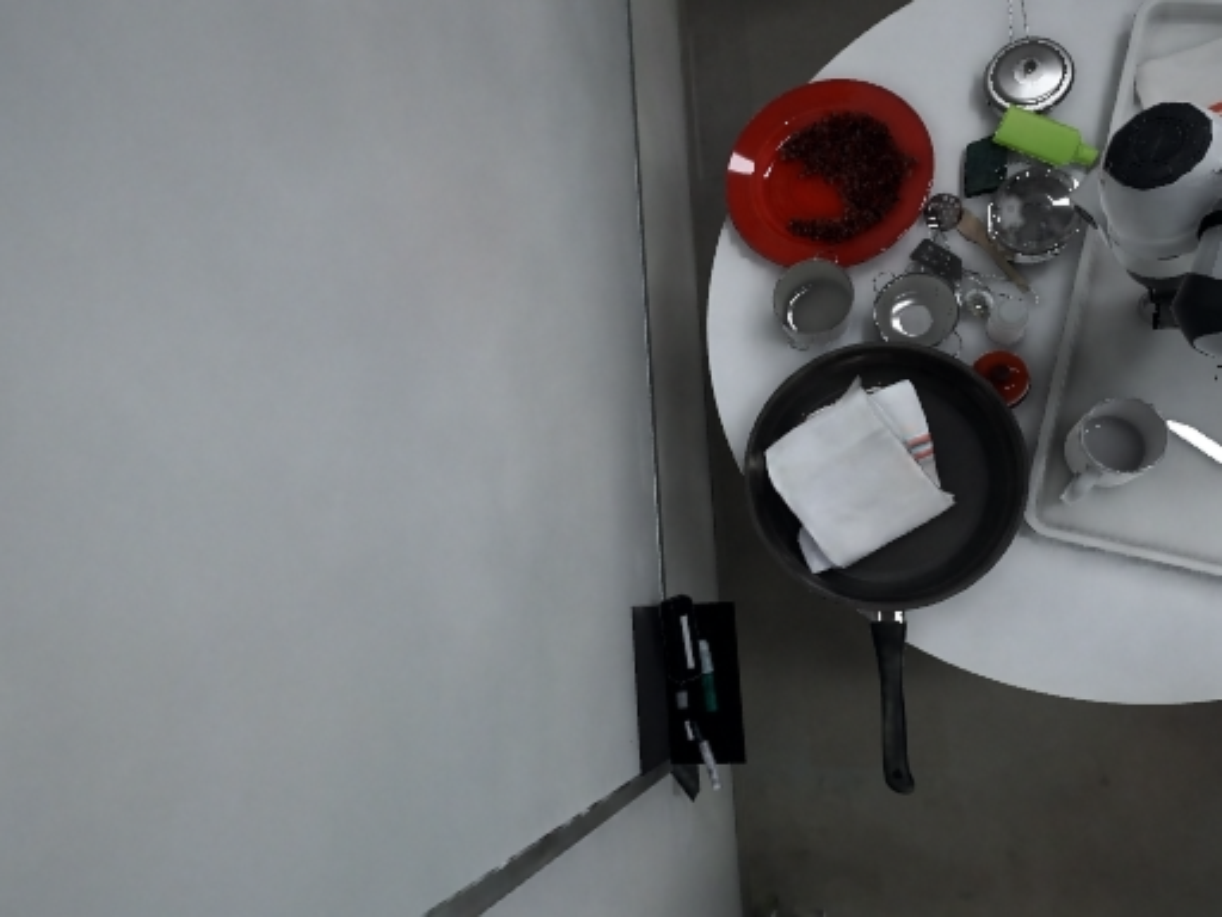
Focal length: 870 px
Q: Estimate how far from the lens the dark green sponge is.
(1) 3818 mm
(2) 7260 mm
(3) 2008 mm
(4) 1056 mm
A: 4
Q: Edge to edge, how wide is the white cloth at x=869, y=502?
(1) 174 mm
(2) 118 mm
(3) 80 mm
(4) 54 mm
A: 1
Q: For the red plate at x=760, y=211 and the white mug, which is farther from the camera?
(1) the red plate
(2) the white mug
A: 1
Q: how wide would u say the white mug is
(1) 40 mm
(2) 19 mm
(3) 168 mm
(4) 82 mm
A: 4
Q: What is the length of the white mug at its widest or tallest, whichever is longer?
(1) 70 mm
(2) 189 mm
(3) 115 mm
A: 3
